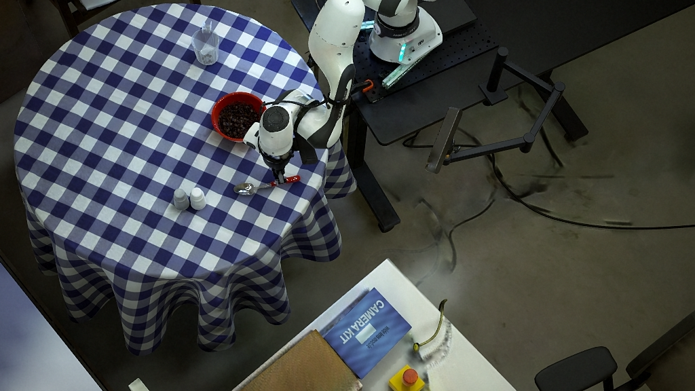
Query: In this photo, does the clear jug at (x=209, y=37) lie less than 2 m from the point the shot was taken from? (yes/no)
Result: No.
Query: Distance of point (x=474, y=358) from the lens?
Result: Around 2.69 m.
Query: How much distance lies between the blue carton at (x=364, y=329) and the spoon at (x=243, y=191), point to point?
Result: Around 0.55 m.
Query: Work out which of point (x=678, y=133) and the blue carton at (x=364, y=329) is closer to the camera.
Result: The blue carton at (x=364, y=329).
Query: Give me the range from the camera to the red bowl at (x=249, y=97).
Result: Around 2.95 m.
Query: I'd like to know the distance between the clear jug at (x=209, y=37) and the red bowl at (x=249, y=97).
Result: Around 0.24 m.
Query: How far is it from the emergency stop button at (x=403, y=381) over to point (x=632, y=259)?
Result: Around 1.41 m.
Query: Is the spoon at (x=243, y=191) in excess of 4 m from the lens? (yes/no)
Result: No.
